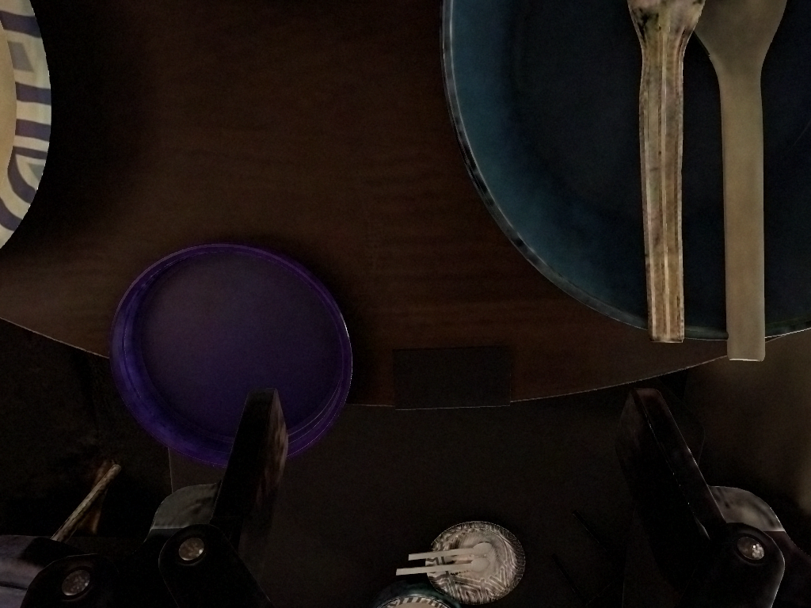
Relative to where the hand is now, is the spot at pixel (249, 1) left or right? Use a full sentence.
To center on the spot at pixel (249, 1), the arm must translate left.
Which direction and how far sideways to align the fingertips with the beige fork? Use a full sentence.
Lining my fingers up with the beige fork takes a sideways move of 6.6 cm to the right.
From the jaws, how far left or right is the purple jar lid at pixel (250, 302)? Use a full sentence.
In the left-right direction, the purple jar lid is displaced from the claw by 7.4 cm to the left.
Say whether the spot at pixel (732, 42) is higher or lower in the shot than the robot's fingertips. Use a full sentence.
The spot at pixel (732, 42) is higher in the shot.
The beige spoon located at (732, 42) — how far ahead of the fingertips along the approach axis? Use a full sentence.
The along-axis distance from the fingertips to the beige spoon located at (732, 42) works out to 8.9 cm.
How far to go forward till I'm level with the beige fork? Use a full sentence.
Depth-wise, along the approach, the beige fork lies in front of the fingers by 7.3 cm.
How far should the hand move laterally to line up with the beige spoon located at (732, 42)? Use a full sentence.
Taken left-right from the claw, the beige spoon located at (732, 42) is located 9.5 cm to the right.
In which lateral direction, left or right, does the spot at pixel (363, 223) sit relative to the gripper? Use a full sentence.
Relative to the gripper, the spot at pixel (363, 223) is on the left.
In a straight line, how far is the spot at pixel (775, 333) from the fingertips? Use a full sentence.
The separation between the fingertips and the spot at pixel (775, 333) measures 10.0 cm.
